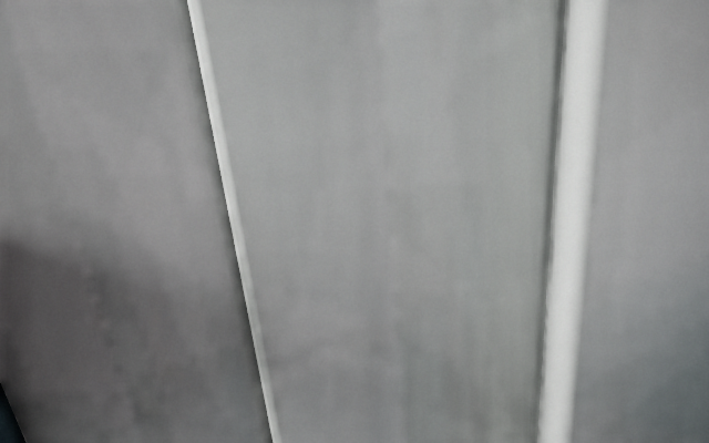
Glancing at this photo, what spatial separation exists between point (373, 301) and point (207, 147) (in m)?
0.018

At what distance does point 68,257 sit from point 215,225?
0.042 ft

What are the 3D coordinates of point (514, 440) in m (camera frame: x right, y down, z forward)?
(0.015, 0.020, 0.061)

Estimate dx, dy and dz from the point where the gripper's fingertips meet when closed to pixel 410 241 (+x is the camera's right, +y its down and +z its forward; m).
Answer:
(0.000, -0.001, -0.020)

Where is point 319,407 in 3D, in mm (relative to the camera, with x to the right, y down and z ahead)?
(-3, 17, 60)

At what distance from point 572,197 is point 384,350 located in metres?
0.021

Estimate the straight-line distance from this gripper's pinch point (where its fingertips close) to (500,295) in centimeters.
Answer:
2.0

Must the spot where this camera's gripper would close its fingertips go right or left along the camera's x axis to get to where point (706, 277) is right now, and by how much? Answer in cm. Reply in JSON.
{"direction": "right", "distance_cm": 2.1}

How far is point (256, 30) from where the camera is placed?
44 millimetres

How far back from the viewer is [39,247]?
54 millimetres

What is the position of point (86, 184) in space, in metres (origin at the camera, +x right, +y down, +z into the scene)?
(-0.021, -0.003, 0.051)

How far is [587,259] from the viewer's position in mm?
47

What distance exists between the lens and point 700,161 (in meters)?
0.043

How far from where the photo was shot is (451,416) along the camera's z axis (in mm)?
60

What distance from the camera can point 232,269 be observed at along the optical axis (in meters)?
0.055

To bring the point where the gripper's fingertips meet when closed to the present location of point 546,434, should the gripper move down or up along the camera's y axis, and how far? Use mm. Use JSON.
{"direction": "down", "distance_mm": 16}

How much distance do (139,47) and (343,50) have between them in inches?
0.57

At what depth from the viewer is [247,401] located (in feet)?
0.202

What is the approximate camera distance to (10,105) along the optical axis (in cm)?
4.9

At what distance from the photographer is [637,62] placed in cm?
4.1

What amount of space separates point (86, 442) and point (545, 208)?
0.159 feet

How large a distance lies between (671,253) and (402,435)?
0.029 m
